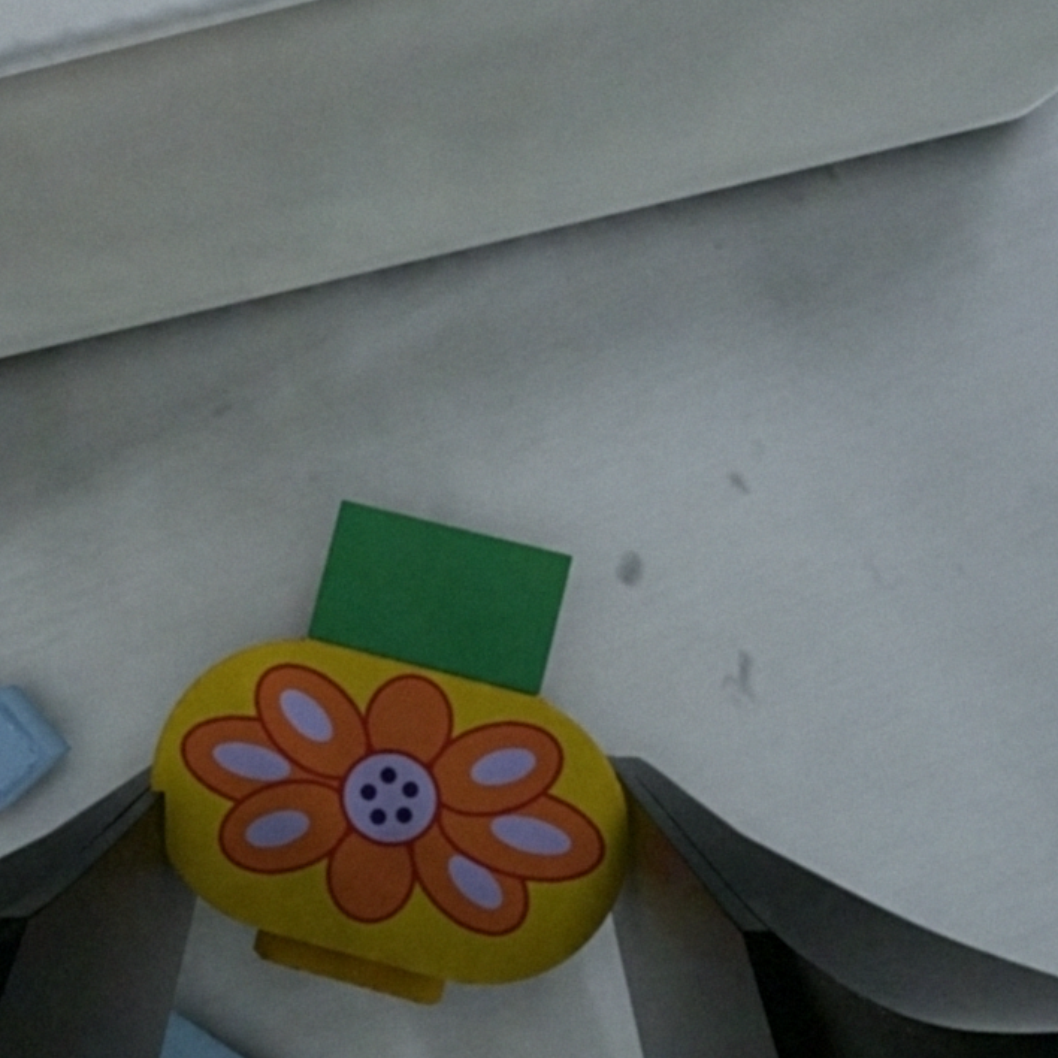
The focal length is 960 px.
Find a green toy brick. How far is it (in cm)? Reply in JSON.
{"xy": [487, 637], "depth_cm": 12.7}
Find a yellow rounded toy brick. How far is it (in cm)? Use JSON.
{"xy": [401, 885], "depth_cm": 12.5}
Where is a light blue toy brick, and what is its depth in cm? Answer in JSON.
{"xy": [8, 735], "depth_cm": 16.4}
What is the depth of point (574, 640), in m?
0.173
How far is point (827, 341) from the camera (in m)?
0.173
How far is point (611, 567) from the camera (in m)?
0.173
